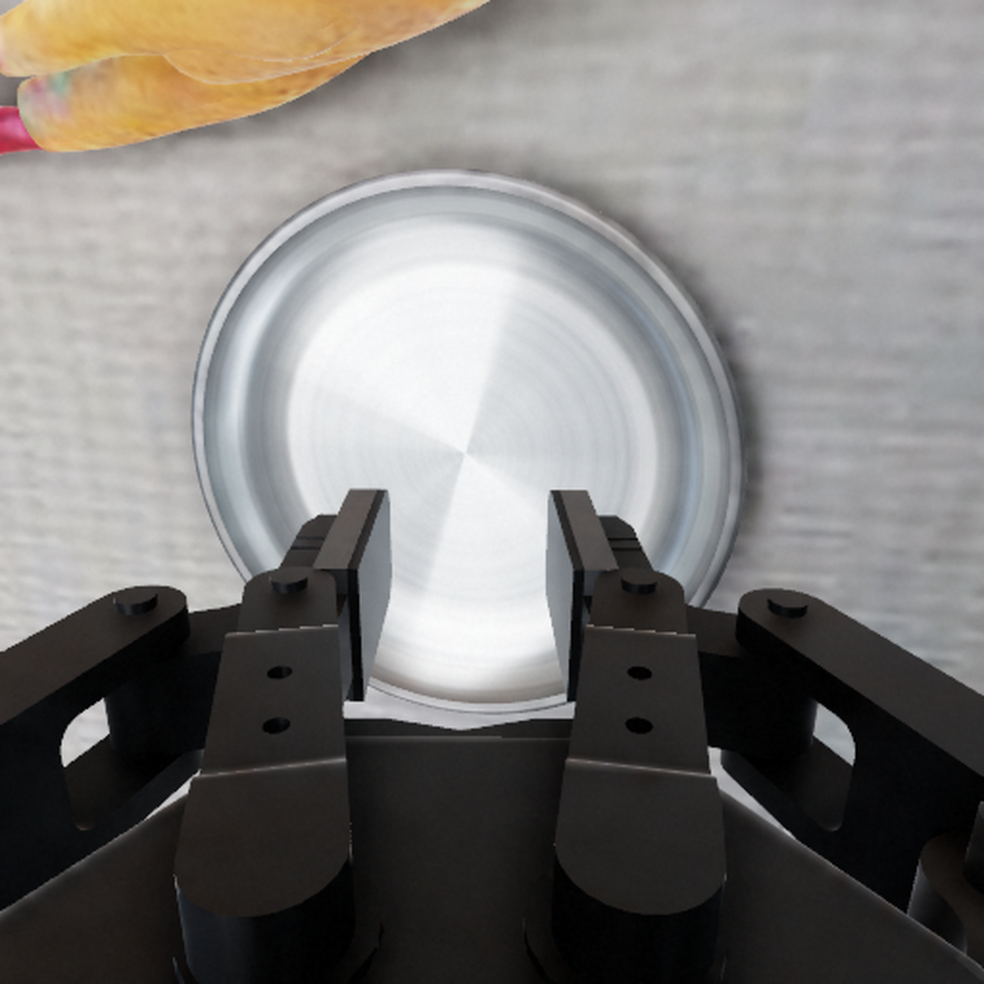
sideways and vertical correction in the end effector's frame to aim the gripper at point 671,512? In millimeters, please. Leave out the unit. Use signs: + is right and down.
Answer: 49, 15
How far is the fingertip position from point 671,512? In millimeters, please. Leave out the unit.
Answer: 76
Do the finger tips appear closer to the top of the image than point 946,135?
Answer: no
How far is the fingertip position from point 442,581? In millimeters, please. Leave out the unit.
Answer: 85
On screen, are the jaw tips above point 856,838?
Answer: yes
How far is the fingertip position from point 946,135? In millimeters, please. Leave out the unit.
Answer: 131
